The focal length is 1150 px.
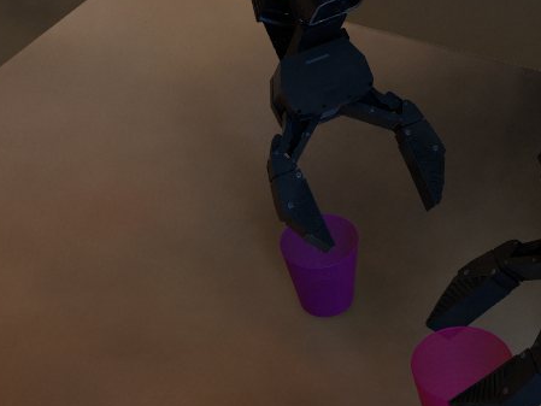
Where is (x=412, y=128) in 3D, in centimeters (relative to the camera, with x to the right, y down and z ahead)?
(12.4, -6.5, 101.4)

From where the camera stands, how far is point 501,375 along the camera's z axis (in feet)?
2.668

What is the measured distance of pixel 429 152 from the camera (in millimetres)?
1013

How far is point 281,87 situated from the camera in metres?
0.987

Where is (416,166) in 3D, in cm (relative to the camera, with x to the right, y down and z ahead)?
(12.7, -3.1, 101.2)

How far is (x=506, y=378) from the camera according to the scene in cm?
80.7

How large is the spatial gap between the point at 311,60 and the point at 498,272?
0.842ft

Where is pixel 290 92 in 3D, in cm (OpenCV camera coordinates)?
(1.7, -9.4, 98.8)

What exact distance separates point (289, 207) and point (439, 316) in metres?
0.167

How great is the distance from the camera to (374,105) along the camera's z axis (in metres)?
1.024

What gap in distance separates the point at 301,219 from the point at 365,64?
0.148 meters

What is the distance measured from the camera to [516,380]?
79.9 cm

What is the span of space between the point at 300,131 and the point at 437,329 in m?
0.220

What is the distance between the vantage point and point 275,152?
0.988 metres

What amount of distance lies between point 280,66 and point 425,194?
0.170 metres

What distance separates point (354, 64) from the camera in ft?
3.290

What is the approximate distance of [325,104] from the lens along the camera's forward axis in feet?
3.249
